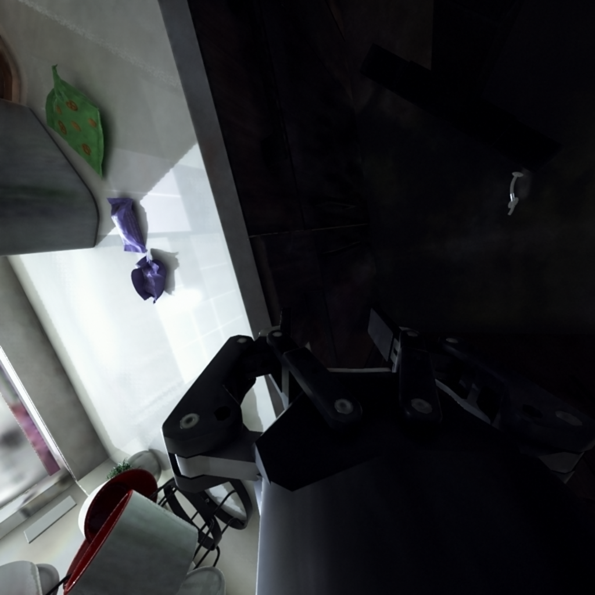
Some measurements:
Q: Determine if the end effector, advanced 0.1 m along its pointing direction, would still be short of the black mug rack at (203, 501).
A: nope
Q: Determine if the end effector, advanced 0.08 m along its pointing direction, would still be short of the purple sachet at (150, 283).
A: yep
Q: Determine if the end effector, advanced 0.31 m along its pointing direction, would still be short of the surface at (90, 55).
A: nope
Q: Determine if the end effector, advanced 0.1 m along its pointing direction, would still be short of the surface at (68, 122).
A: yep
